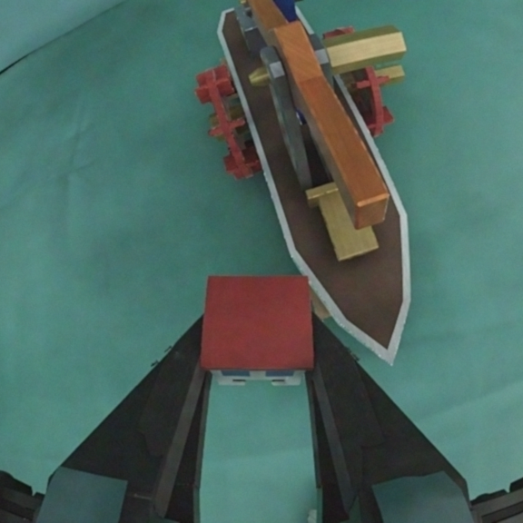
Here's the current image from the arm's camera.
Give me the side offset to the wheel at column 224, row 128, measured from the fingertips. [mm]
left by 17 mm
Quick one: is the pin at column 387, row 41 leftward of the tool tip?
(A) Yes
(B) No
(B)
How much further along its pointing direction must the tool tip go to reach the level of the pin at column 387, row 41?
(A) 31 mm
(B) 15 mm
(C) 135 mm
(D) 64 mm
(A)
After a 49 mm push forward along its pointing axis, is the end effector still shy of the wheel at column 224, row 128?
(A) No
(B) Yes
(B)
